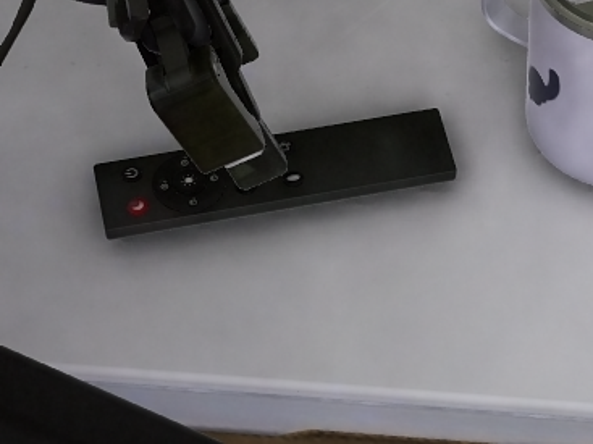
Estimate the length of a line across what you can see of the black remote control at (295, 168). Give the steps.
Physical size ~ 15.0 cm
Edges: (100, 202), (449, 142)
Size in pixels = sqrt((449 - 100)**2 + (202 - 142)**2) = 354 px
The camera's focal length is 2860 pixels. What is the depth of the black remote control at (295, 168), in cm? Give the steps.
Distance = focal length * physical size / size in pixels = 2860 * 15.0 / 354 = 121.2 cm
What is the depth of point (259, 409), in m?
1.18
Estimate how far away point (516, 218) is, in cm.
123.0
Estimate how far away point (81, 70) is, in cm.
128.1
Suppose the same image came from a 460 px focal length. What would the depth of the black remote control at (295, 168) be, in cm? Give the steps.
Distance = focal length * physical size / size in pixels = 460 * 15.0 / 354 = 19.5 cm
